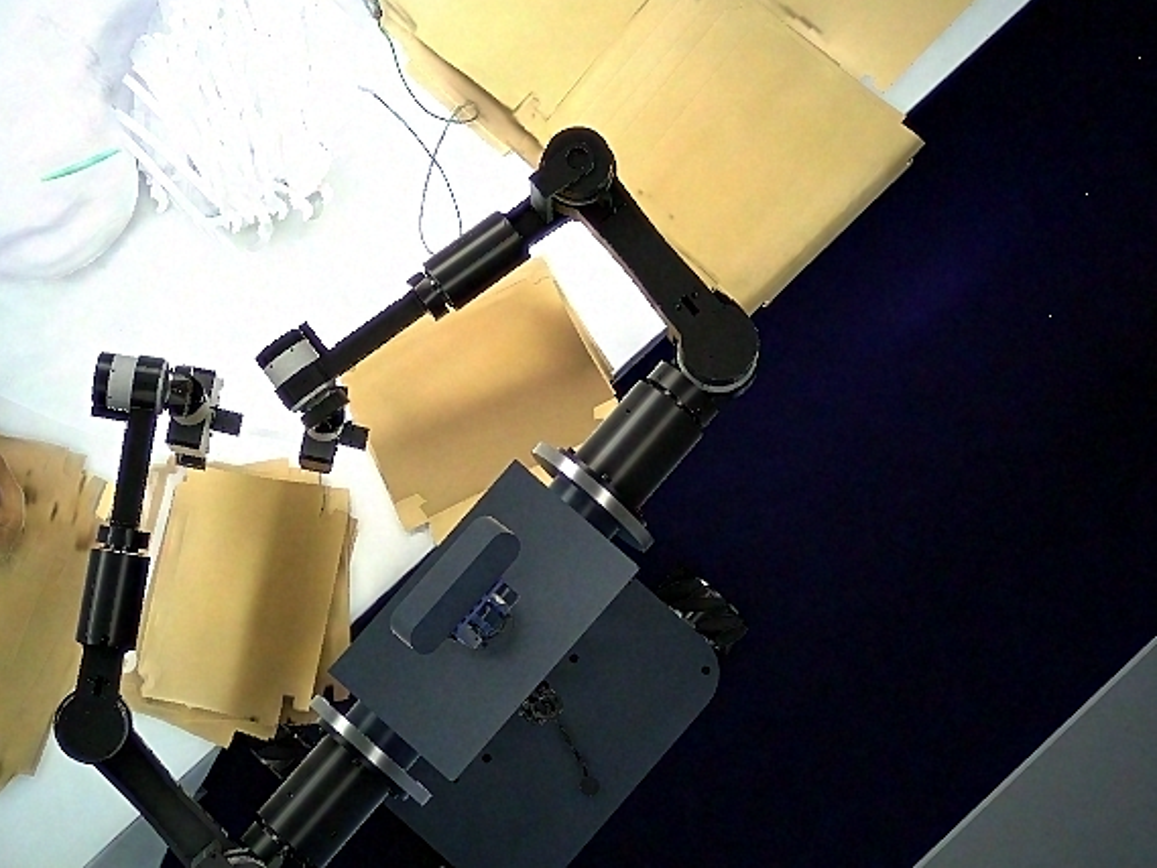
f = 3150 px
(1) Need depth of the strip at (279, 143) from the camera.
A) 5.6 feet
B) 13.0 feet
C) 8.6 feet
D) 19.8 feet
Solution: B
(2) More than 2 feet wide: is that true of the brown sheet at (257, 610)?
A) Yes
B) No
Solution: B
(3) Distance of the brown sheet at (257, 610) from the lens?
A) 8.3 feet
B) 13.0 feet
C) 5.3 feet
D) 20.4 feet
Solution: B
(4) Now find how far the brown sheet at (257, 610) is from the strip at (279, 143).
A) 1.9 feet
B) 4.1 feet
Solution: A
